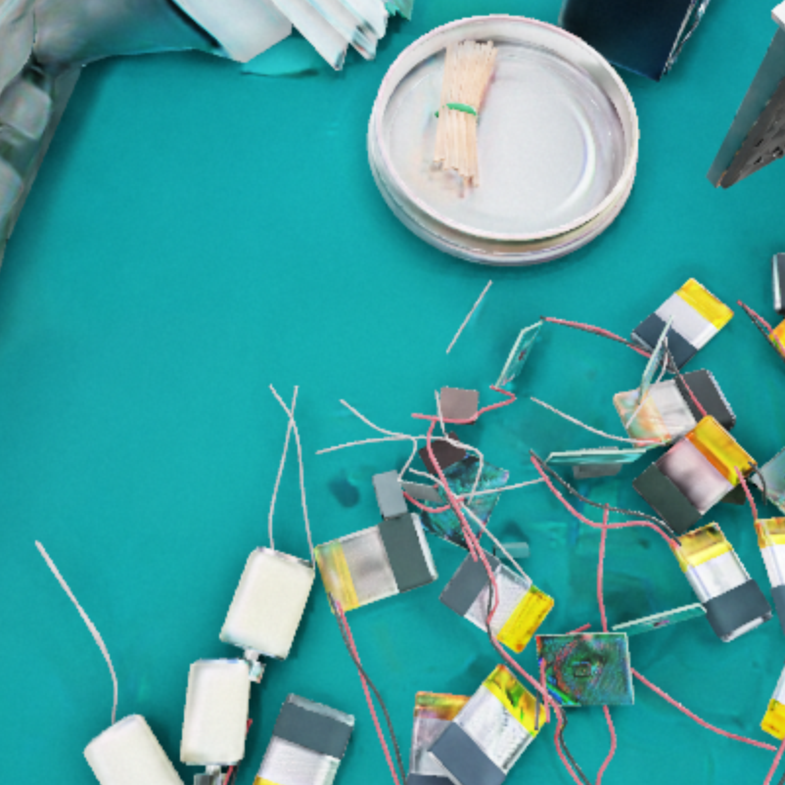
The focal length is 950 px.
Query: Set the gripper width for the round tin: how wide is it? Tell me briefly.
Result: That'd be about 0.090 m.
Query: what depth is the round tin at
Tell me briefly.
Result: It's about 0.334 m away.
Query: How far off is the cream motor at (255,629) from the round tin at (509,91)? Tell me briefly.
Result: It's about 0.200 m.
